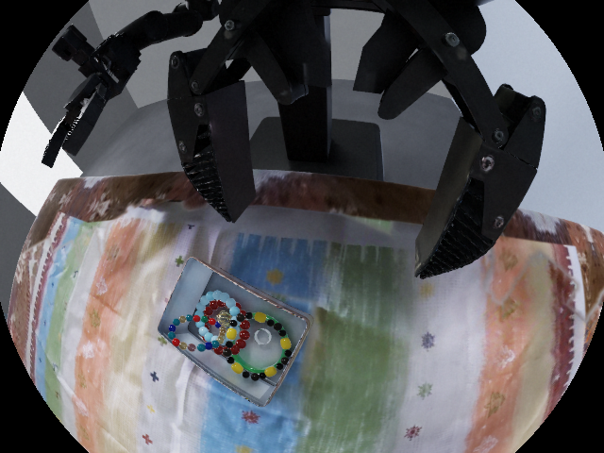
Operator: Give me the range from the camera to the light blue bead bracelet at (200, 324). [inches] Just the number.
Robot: 9.0
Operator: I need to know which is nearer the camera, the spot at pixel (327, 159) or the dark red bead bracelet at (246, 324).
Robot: dark red bead bracelet at (246, 324)
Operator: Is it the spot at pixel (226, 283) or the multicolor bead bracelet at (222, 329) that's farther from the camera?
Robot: spot at pixel (226, 283)
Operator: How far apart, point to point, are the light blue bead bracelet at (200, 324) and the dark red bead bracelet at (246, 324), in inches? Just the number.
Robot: 2.6
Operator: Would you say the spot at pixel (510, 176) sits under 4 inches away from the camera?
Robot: yes
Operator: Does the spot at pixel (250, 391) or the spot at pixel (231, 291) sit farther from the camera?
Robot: spot at pixel (231, 291)
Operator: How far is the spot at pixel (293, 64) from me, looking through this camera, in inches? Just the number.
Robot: 2.2
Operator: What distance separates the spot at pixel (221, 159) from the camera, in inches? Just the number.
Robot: 3.3
